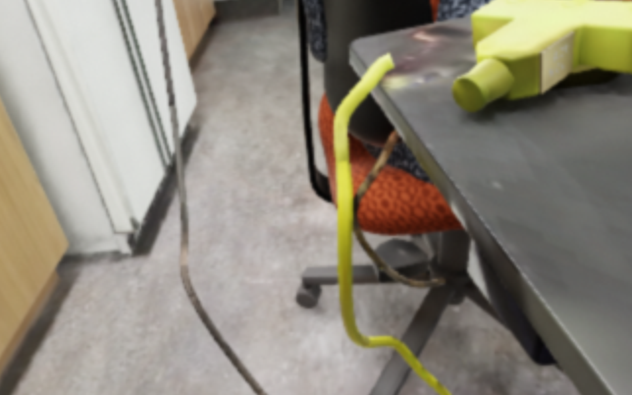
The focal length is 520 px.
[request] How far is the yellow cord at column 342, row 276 from the yellow power outlet block at column 532, row 28? Measure in centimetres. No need to be exact. Answer in JSON.
[reply] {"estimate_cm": 19}
[request] Pixel column 444, row 378 is how far from the camera? Measure in centimetres. No need to be exact. Answer in JSON.
[reply] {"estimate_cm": 104}
[request] What's the camera's distance to the yellow power outlet block at column 532, row 28? Measure in centimetres. No need to be exact. Answer in JSON.
[reply] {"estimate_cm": 33}
[request] how far away is the yellow cord at column 342, row 276 from the camera in this shot
Measure in centimetres. No need to be exact. Answer in JSON.
[reply] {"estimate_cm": 37}
[request] From the camera, how far is pixel column 507, row 120? Measure in centimetres. No need to be exact. Answer in JSON.
[reply] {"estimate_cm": 31}
[request] How distant is pixel column 26, row 295 from pixel column 444, row 378? Measure in centimetres. No need to be exact. Answer in JSON.
[reply] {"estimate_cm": 92}
